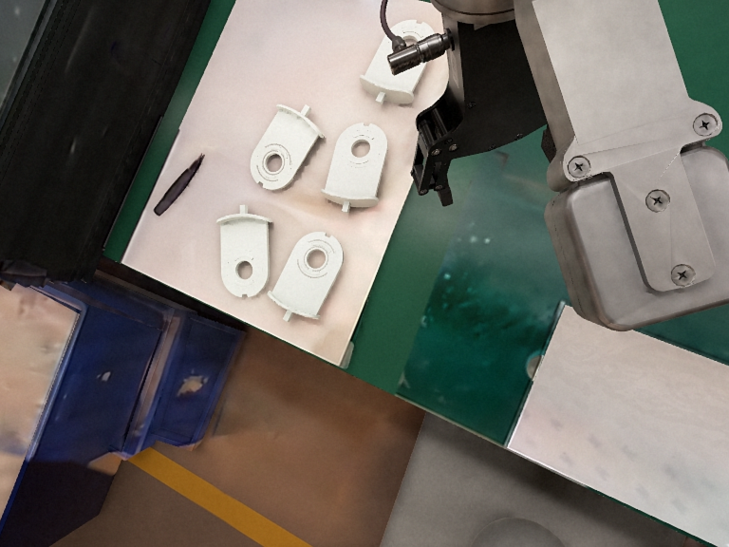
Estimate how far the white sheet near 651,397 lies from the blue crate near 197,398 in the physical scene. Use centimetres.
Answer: 118.2 cm
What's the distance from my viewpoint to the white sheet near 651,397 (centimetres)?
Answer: 35.5 cm
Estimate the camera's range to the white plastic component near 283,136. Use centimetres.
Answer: 45.7 cm
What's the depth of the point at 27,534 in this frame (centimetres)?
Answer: 96.2 cm
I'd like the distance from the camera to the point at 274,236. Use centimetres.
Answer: 45.8 cm
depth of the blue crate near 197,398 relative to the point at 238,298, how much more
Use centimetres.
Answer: 79.6 cm
